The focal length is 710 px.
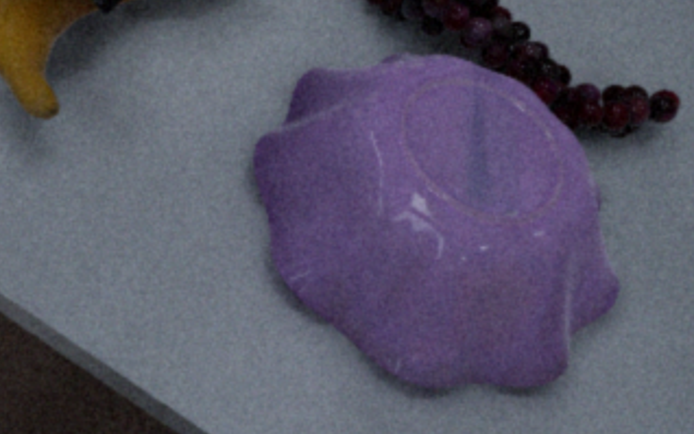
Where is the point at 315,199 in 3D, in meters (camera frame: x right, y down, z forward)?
(-0.017, -0.010, 0.366)

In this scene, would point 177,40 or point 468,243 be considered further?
point 177,40

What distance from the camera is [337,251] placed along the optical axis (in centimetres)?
35.1

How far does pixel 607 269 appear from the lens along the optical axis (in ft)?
1.337

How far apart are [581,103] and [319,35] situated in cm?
17.8

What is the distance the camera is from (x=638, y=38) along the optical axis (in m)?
0.581

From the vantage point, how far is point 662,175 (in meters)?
0.501

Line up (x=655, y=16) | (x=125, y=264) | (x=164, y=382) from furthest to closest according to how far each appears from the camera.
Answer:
(x=655, y=16) → (x=125, y=264) → (x=164, y=382)

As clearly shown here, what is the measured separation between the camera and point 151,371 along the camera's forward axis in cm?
32.6

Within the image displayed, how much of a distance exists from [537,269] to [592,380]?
8.5cm

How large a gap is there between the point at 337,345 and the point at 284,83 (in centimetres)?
16.9

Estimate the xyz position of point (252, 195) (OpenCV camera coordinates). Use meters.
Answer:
(-0.053, -0.013, 0.390)

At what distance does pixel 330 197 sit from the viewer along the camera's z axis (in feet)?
1.176

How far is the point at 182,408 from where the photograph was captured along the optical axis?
0.322m

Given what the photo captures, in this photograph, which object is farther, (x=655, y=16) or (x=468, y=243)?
(x=655, y=16)

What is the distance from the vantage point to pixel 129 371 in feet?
1.059

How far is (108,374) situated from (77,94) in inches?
6.19
